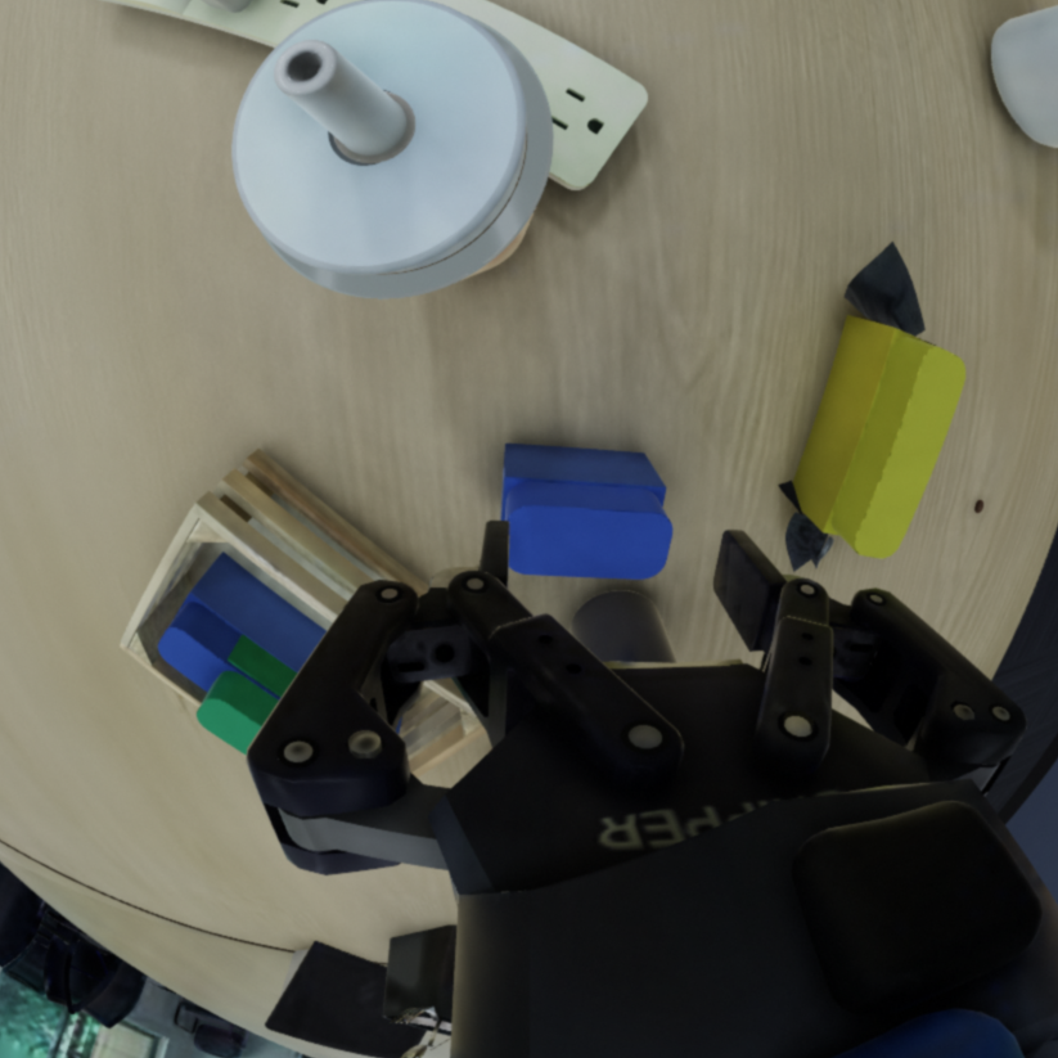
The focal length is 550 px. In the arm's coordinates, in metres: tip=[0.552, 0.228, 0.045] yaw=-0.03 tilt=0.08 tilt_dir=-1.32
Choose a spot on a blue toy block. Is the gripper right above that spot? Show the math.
Blue toy block: pixel (604, 520)
Where the gripper would land: (604, 519)
Offset right in the picture: about 0.000 m
Offset up in the picture: about 0.000 m
Picture right, in the arm's axes = (cos(yaw), sin(yaw)) = (cos(-0.03), sin(-0.03)) = (1.000, -0.030)
Picture up, in the arm's axes = (-sin(yaw), cos(yaw)) = (0.030, 1.000)
Move = offset right * picture right + offset up * picture up = 0.000 * (1.000, -0.030) + 0.000 * (0.030, 1.000) = (0.000, 0.000) m
New position = tip + move = (0.552, 0.228) + (0.000, 0.000) = (0.552, 0.228) m
Length of the move = sqrt(0.000^2 + 0.000^2) = 0.000 m
Lined up (within 0.02 m)? 0.000 < 0.02, so yes
